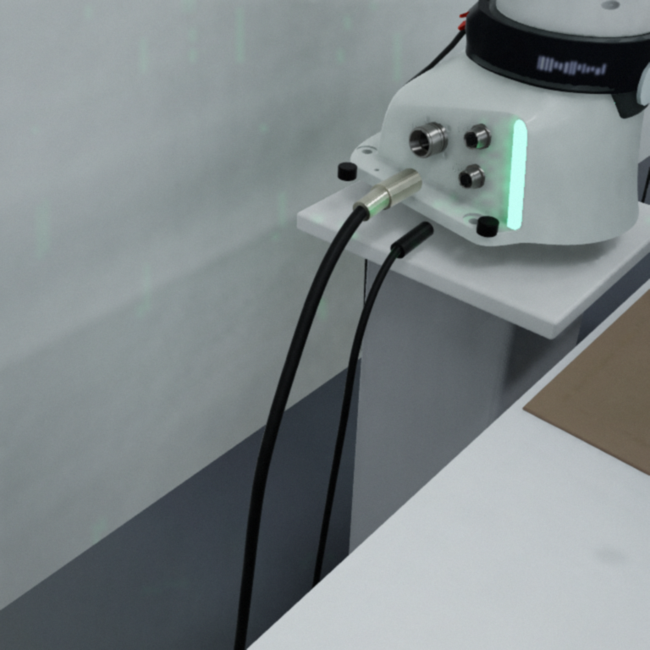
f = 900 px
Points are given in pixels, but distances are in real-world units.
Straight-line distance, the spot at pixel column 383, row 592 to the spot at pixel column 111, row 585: 99.7 centimetres.
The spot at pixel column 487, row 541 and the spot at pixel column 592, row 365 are 10.4 centimetres apart.
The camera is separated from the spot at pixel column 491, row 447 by 31.5 centimetres.
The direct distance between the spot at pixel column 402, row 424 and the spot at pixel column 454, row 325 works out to 13.0 centimetres.
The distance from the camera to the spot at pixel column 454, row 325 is 70.4 centimetres.
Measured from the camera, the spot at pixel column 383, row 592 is 26.2 centimetres away.
